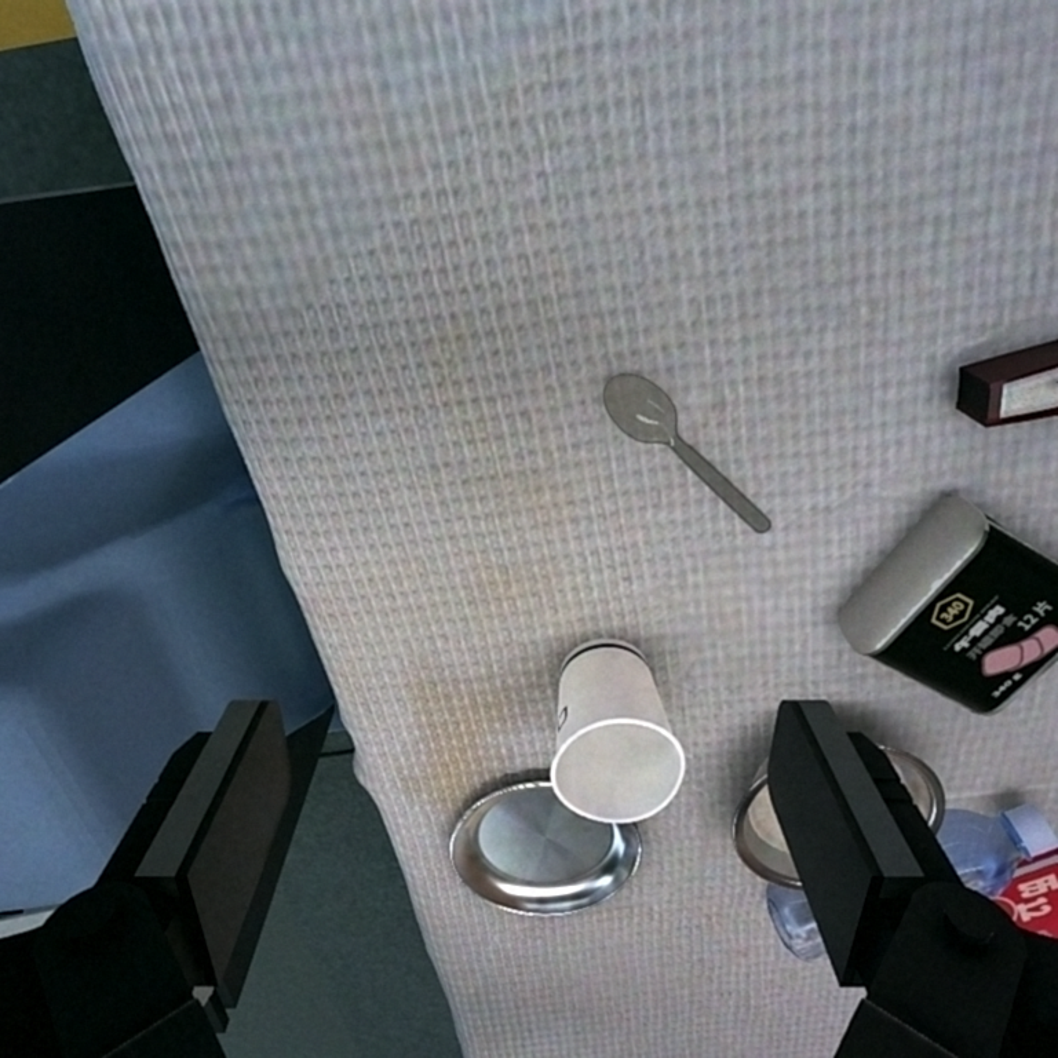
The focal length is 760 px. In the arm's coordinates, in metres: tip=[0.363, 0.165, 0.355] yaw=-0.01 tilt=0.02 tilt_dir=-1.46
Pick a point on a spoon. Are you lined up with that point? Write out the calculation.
Spoon: at (648, 404)
Going straight down, the gripper lands at: (527, 339)
Offset right in the picture ≈ 0.064 m
Offset up in the picture ≈ -0.033 m
Picture right, in the arm's axes = (cos(yaw), sin(yaw)) = (cos(-0.01), sin(-0.01)) = (1.000, -0.010)
Picture up, in the arm's axes = (-sin(yaw), cos(yaw)) = (0.010, 1.000)
Move = offset right × picture right + offset up × picture up = 0.064 × (1.000, -0.010) + (-0.033) × (0.010, 1.000) = (0.064, -0.034) m
New position = tip + move = (0.363, 0.165) + (0.064, -0.034) = (0.427, 0.131) m
Distance to move = √(0.064² + (-0.034)²) = 0.072 m
Lined up (within 0.02 m)? 0.072 ≥ 0.02, so no
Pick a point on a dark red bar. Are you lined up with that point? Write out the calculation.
Dark red bar: at (1029, 393)
Going straight down, the gripper lands at: (527, 339)
Offset right in the picture ≈ 0.247 m
Offset up in the picture ≈ -0.021 m
Picture right, in the arm's axes = (cos(yaw), sin(yaw)) = (cos(-0.01), sin(-0.01)) = (1.000, -0.010)
Picture up, in the arm's axes = (-sin(yaw), cos(yaw)) = (0.010, 1.000)
Move = offset right × picture right + offset up × picture up = 0.247 × (1.000, -0.010) + (-0.021) × (0.010, 1.000) = (0.247, -0.023) m
New position = tip + move = (0.363, 0.165) + (0.247, -0.023) = (0.610, 0.142) m
Distance to move = √(0.247² + (-0.023)²) = 0.248 m
Lined up (within 0.02 m)? 0.248 ≥ 0.02, so no
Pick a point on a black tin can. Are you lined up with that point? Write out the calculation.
Black tin can: at (945, 518)
Going straight down, the gripper lands at: (527, 339)
Offset right in the picture ≈ 0.230 m
Offset up in the picture ≈ -0.096 m
Picture right, in the arm's axes = (cos(yaw), sin(yaw)) = (cos(-0.01), sin(-0.01)) = (1.000, -0.010)
Picture up, in the arm's axes = (-sin(yaw), cos(yaw)) = (0.010, 1.000)
Move = offset right × picture right + offset up × picture up = 0.230 × (1.000, -0.010) + (-0.096) × (0.010, 1.000) = (0.229, -0.098) m
New position = tip + move = (0.363, 0.165) + (0.229, -0.098) = (0.592, 0.067) m
Distance to move = √(0.229² + (-0.098)²) = 0.249 m
Lined up (within 0.02 m)? 0.249 ≥ 0.02, so no
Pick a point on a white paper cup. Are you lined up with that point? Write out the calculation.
White paper cup: at (599, 707)
Going straight down, the gripper lands at: (527, 339)
Offset right in the picture ≈ 0.039 m
Offset up in the picture ≈ -0.183 m
Picture right, in the arm's axes = (cos(yaw), sin(yaw)) = (cos(-0.01), sin(-0.01)) = (1.000, -0.010)
Picture up, in the arm's axes = (-sin(yaw), cos(yaw)) = (0.010, 1.000)
Move = offset right × picture right + offset up × picture up = 0.039 × (1.000, -0.010) + (-0.183) × (0.010, 1.000) = (0.037, -0.183) m
New position = tip + move = (0.363, 0.165) + (0.037, -0.183) = (0.400, -0.018) m
Distance to move = √(0.037² + (-0.183)²) = 0.187 m
Lined up (within 0.02 m)? 0.187 ≥ 0.02, so no
